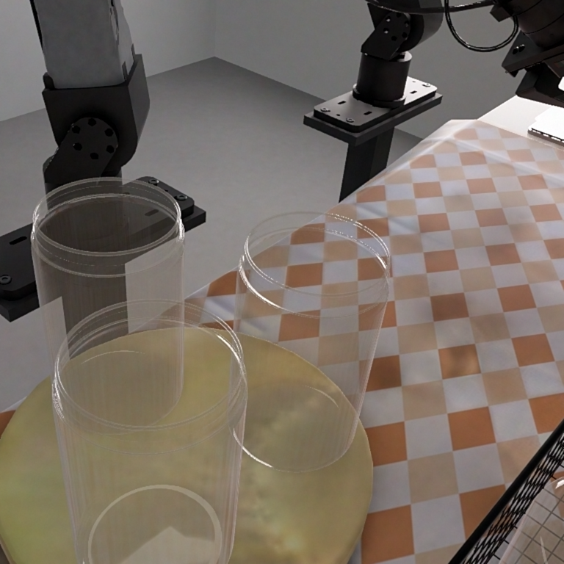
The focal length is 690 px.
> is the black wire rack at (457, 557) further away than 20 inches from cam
No
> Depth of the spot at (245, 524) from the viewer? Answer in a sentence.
From the lens, the spot at (245, 524) is about 14.5 inches away.
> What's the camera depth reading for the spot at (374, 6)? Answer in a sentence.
The depth at the spot at (374, 6) is 31.6 inches.
